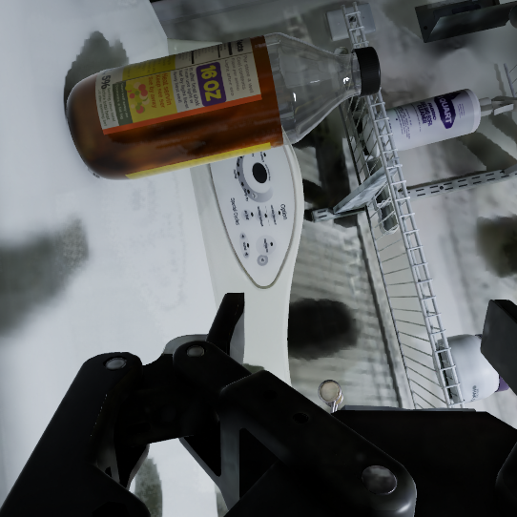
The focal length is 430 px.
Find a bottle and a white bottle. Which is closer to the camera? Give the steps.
Bottle: at (172, 120), depth ≈ 25.1 cm
White bottle: at (465, 119), depth ≈ 78.3 cm
Compare the depths: 25.1 < 78.3
Closer: bottle
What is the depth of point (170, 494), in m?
0.288
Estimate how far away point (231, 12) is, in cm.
102.9
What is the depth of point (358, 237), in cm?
97.1
